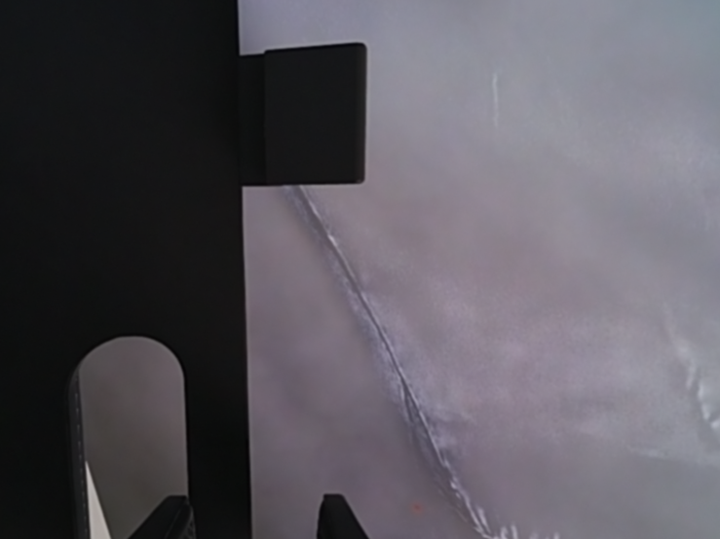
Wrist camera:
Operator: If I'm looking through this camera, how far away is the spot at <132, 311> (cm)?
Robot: 10.9 cm
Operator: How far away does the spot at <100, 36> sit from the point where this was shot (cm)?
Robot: 9.8 cm
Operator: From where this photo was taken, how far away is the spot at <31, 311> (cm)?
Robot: 10.4 cm
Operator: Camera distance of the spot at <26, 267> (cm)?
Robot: 10.2 cm
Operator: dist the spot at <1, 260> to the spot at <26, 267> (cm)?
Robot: 0.5 cm
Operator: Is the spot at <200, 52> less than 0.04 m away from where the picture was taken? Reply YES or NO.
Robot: NO
